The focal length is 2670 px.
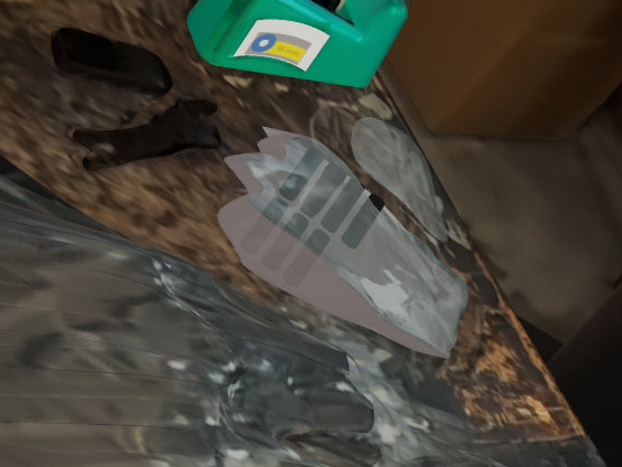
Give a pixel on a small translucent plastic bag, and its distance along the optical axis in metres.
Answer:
(385,160), 2.545 metres

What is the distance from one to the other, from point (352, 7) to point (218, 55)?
0.505ft

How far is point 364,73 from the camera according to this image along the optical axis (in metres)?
2.608

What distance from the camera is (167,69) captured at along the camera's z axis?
2.470 m

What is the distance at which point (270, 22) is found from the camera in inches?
98.42

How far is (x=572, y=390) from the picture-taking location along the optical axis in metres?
2.869

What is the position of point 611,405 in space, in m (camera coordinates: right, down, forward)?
(0.320, 0.183, 2.842)

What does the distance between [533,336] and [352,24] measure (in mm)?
782

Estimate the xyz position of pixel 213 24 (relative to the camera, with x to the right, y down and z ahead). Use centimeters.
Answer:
(-9.2, -19.6, 250.9)

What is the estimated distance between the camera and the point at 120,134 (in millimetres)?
2383

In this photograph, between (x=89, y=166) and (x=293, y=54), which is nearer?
(x=89, y=166)

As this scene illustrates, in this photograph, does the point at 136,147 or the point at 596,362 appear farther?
the point at 596,362

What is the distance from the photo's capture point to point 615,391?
2.833 meters

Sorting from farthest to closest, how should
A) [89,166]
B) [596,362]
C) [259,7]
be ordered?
[596,362] > [259,7] > [89,166]

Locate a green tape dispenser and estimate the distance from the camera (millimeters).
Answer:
(356, 30), 2564 millimeters

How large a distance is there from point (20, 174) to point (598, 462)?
601 mm

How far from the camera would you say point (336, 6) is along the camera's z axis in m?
2.553

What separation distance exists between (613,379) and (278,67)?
545mm

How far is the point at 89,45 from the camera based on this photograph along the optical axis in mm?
2426
